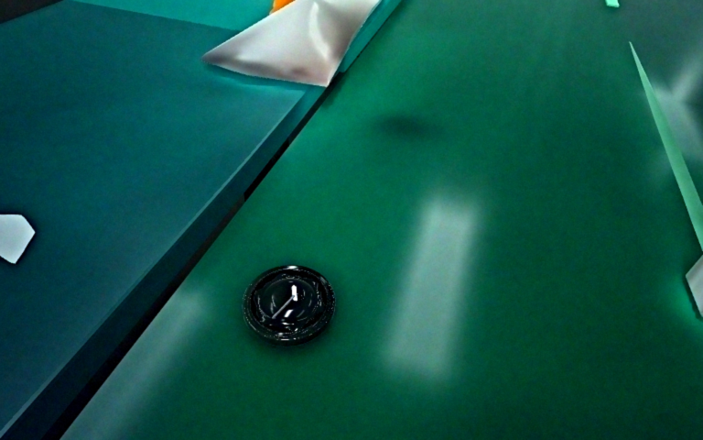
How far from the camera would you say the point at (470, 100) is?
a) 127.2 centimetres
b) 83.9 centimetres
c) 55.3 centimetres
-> c)
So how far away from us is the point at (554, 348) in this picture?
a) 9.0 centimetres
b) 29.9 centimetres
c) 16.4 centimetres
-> b)
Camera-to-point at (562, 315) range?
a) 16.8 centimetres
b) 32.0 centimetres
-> b)
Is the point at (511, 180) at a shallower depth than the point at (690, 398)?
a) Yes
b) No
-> b)
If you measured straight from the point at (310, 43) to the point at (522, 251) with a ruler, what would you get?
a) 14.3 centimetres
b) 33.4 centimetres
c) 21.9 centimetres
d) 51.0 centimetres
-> b)
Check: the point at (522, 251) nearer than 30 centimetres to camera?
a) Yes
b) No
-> b)
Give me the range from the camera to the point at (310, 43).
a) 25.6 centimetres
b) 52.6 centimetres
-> b)
